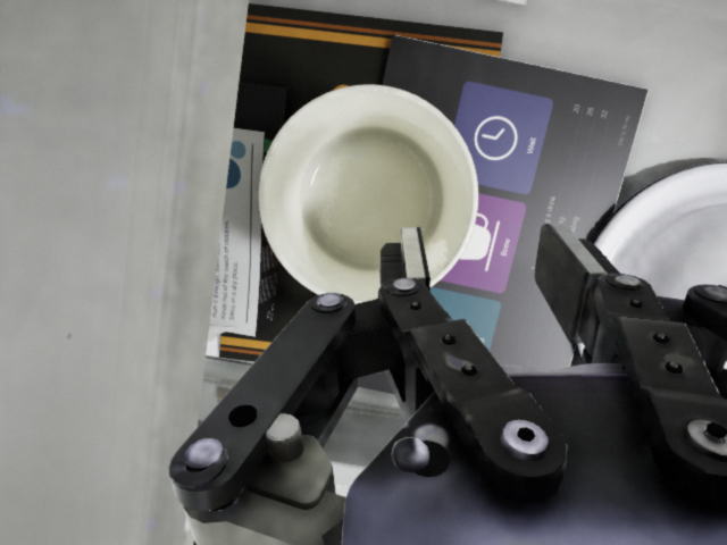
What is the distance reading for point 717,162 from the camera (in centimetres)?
28.2

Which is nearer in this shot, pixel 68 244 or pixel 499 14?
pixel 68 244

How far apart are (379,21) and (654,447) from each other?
0.887 feet

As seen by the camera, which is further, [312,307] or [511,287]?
[511,287]

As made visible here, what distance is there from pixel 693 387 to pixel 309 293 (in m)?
0.242

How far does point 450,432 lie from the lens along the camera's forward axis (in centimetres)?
8.1

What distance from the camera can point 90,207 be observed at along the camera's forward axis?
10.8 centimetres

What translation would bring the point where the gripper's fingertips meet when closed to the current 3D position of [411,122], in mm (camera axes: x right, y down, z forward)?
(-16, -63, 65)

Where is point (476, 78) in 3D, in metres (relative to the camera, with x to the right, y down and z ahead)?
(0.064, -0.110, 0.280)

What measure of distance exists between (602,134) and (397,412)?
203mm

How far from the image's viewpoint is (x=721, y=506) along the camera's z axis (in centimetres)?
6.7

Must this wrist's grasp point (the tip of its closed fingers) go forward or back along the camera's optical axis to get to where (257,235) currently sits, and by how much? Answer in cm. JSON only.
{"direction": "forward", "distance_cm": 9.7}

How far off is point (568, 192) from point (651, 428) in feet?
0.774

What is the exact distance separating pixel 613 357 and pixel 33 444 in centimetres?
13.3

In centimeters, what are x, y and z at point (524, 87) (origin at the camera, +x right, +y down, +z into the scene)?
(9.1, -10.5, 28.0)

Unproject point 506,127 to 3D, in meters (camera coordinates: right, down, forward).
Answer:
(0.082, -0.083, 0.283)

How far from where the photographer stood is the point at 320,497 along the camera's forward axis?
0.079 meters

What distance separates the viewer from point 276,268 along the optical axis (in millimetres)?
294

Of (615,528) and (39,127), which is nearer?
(615,528)

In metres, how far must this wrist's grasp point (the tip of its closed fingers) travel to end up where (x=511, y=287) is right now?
0.140

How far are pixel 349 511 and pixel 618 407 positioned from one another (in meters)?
0.049

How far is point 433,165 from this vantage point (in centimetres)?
27.0

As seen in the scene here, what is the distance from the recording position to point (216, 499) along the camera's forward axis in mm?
75

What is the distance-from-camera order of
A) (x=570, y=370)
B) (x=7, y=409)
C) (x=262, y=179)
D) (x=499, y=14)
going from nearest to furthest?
(x=570, y=370) → (x=7, y=409) → (x=262, y=179) → (x=499, y=14)

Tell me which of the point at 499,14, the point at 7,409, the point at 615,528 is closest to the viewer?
the point at 615,528

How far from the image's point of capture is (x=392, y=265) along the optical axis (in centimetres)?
14.4

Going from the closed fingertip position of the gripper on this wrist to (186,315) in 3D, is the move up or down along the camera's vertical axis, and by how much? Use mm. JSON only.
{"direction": "down", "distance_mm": 18}
